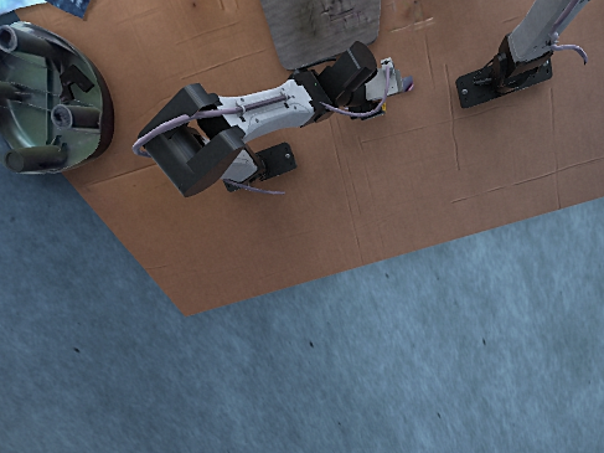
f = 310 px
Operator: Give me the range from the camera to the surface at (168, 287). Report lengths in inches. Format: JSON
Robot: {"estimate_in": 41.0}
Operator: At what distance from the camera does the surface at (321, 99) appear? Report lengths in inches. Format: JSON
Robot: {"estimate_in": 22.2}
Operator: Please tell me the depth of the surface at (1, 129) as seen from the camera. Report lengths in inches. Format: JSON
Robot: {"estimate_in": 41.0}
